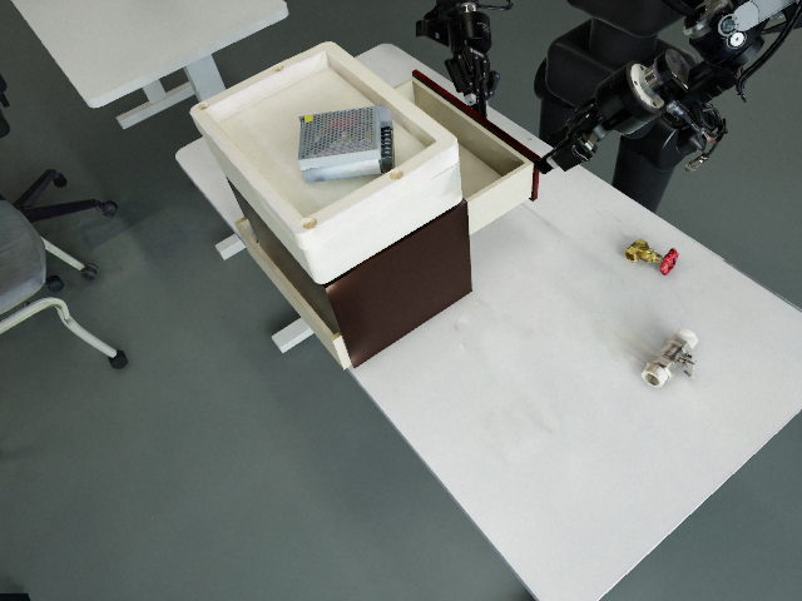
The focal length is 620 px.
Estimate the distance between the camera and the chair seen at (x=16, y=271). Answer in centimetres. Round it. Don't use digits. one hundred sixty-four centimetres
Tell me if the silver metal power supply would slide into a 10 centimetres opening without touching the sides. Reply YES or NO. NO
Report the depth value at the brass valve seen at (x=639, y=249). Answer in centimetres. Round it. Don't use digits. one hundred three centimetres
Give me the depth of the silver metal valve seen at (x=653, y=376). Answer in centimetres. Round it. Don't use digits. ninety-one centimetres
